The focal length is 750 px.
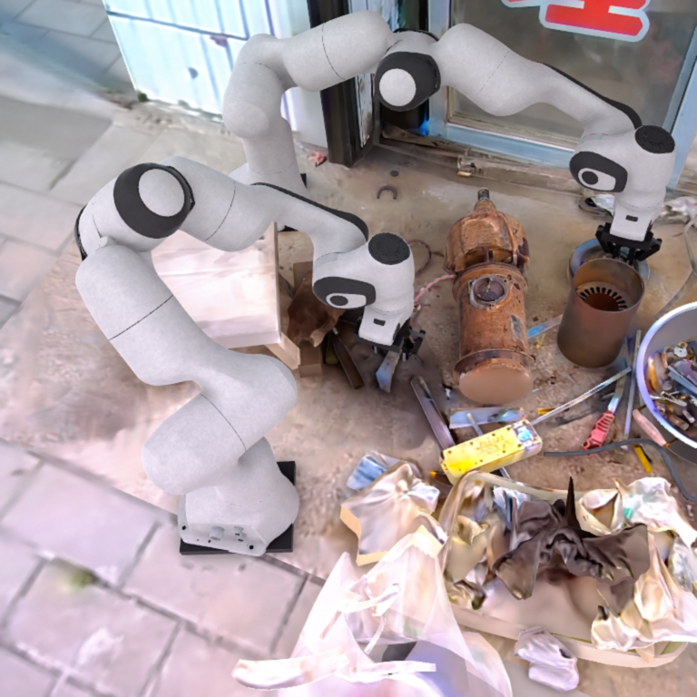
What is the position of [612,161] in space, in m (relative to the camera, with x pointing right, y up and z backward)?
(0.476, 0.338, -1.358)

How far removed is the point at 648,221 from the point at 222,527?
0.959 meters

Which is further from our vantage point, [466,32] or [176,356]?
[466,32]

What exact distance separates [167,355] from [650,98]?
1.278m

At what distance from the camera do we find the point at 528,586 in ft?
3.729

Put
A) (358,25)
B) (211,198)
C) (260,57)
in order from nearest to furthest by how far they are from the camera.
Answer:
1. (211,198)
2. (358,25)
3. (260,57)

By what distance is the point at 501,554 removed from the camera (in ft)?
4.129

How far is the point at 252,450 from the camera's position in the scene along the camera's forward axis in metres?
1.193

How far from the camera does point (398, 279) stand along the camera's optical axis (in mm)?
1275

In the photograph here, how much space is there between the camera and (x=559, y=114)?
6.011ft

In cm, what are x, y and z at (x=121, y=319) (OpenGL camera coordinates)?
(-30.6, 4.0, -101.2)

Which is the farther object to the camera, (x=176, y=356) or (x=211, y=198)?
(x=211, y=198)

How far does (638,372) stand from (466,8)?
3.033 feet

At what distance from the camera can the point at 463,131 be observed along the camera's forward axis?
1943 mm

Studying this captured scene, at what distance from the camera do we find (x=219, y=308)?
1.375 m

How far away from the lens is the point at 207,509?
4.279 ft

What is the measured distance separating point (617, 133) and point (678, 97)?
0.381 m
